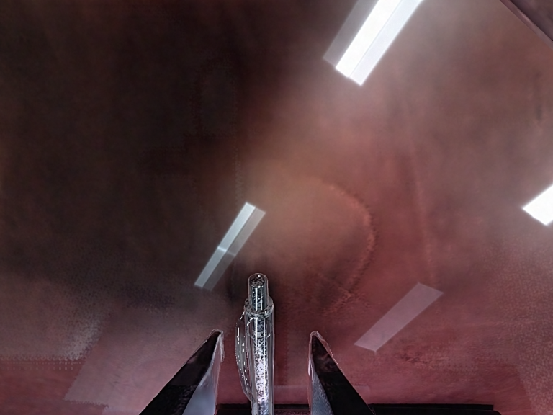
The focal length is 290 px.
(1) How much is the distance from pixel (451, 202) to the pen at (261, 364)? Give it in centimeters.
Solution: 8.1 centimeters
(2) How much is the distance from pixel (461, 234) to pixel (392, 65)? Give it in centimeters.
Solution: 5.4 centimeters
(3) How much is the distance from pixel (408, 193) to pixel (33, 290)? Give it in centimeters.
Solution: 13.3 centimeters
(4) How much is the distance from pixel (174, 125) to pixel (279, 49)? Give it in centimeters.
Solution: 3.1 centimeters
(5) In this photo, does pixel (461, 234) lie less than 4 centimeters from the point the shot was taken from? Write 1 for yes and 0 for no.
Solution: 0
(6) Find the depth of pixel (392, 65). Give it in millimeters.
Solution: 62 millimeters
